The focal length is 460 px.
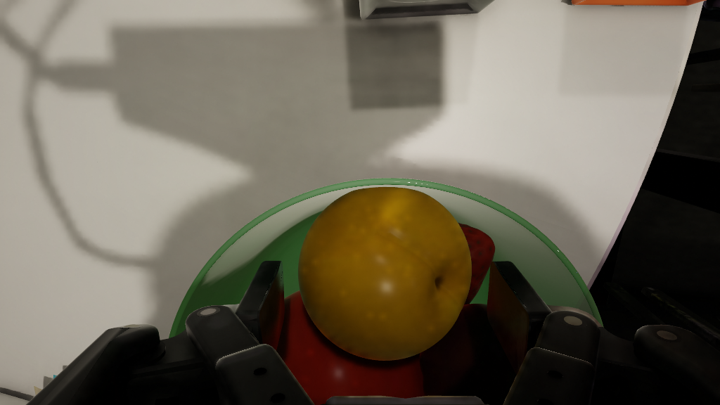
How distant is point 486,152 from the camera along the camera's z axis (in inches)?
8.70

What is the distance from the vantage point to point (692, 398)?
0.103m

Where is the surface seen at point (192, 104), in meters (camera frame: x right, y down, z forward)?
(-0.080, -0.047, 0.218)

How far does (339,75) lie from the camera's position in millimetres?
214

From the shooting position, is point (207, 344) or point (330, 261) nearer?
point (207, 344)

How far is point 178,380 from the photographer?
10.3cm

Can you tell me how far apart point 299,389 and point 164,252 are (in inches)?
7.05

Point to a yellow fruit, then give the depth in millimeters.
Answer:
(408,258), 136 millimeters

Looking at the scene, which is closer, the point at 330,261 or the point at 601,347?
the point at 601,347

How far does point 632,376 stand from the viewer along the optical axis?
3.98 inches

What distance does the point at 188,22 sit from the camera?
0.210 metres

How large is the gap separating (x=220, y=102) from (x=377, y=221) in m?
0.118

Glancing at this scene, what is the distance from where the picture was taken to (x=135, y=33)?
0.211m

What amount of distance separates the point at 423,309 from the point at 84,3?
203mm

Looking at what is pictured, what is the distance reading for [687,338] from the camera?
0.332 ft

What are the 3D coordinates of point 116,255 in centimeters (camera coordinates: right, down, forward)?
(-12.5, 2.7, 23.4)

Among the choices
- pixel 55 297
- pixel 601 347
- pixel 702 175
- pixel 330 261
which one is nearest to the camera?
pixel 601 347

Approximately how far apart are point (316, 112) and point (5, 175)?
0.158 meters
